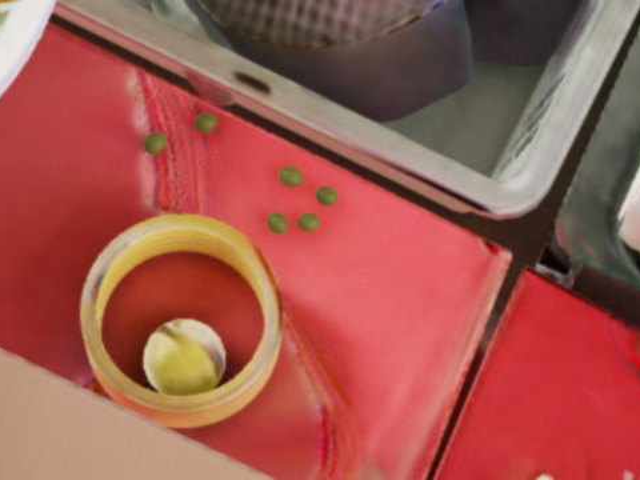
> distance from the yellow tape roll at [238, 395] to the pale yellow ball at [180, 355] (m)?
0.04 m.
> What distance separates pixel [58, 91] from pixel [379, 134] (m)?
0.17 m.
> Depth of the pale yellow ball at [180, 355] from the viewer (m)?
1.39 m.
